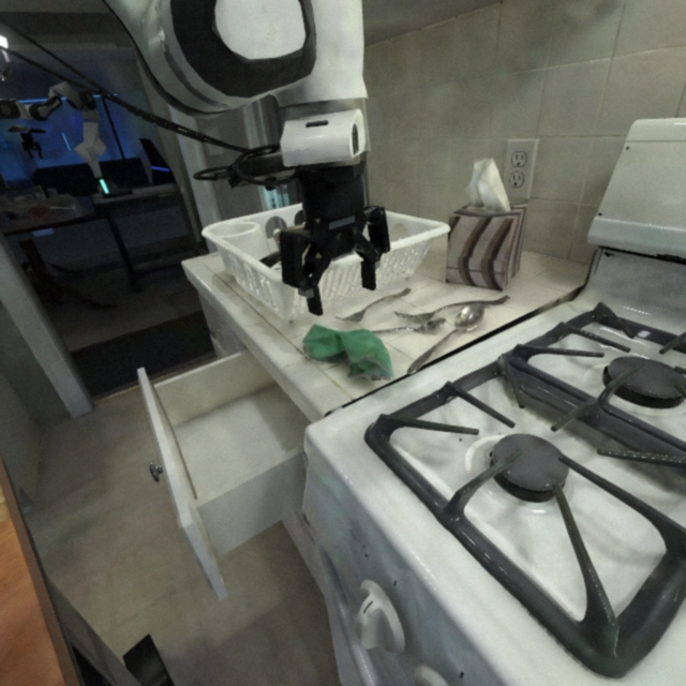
the striped tissue box at 474,236 depth estimate	656 mm
measured depth of point 93,683	455 mm
3D distance between the green cloth at 326,343 and the white dish rack at 238,251	259 mm
the stove knob at 376,629 range from camera	314 mm
camera range to point 26,420	1765 mm
the green cloth at 326,343 depth	524 mm
